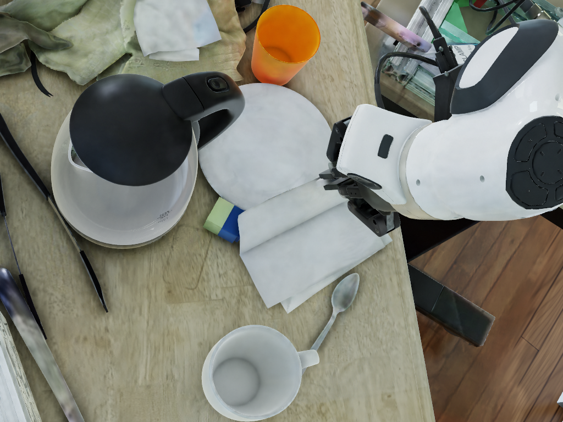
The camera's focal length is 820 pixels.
what depth is the glass electric kettle located at column 119, row 155 at
(Unit: inches)
Answer: 29.5
Length of the straight line joining the glass electric kettle located at column 119, row 155 and the white cup located at column 271, row 365, in inches?
Answer: 11.7
Does the orange cup located at column 294, row 29 lie beyond 18 inches of the camera?
Answer: Yes
what depth is the white cup located at column 271, row 365 at
(Unit: inches)
Answer: 35.2
Tell me which of pixel column 172, row 98 and pixel column 234, row 376 is more distant from the lens.
Answer: pixel column 234, row 376
